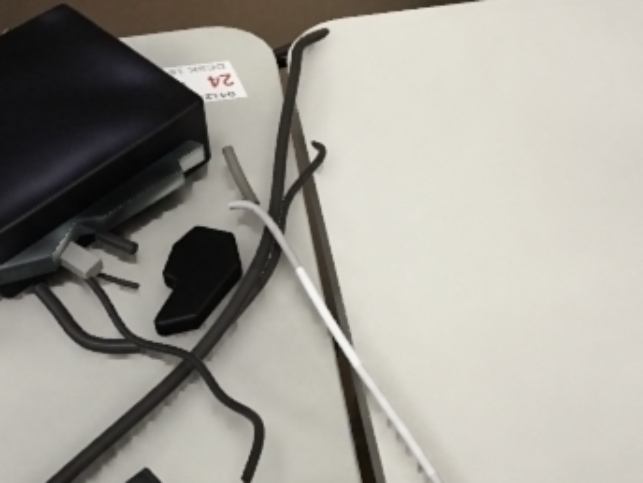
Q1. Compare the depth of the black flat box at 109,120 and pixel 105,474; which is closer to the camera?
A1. pixel 105,474

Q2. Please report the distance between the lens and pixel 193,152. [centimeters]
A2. Somewhere near 38 cm.

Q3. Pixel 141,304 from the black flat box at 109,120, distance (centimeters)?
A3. About 8 cm, straight-line.

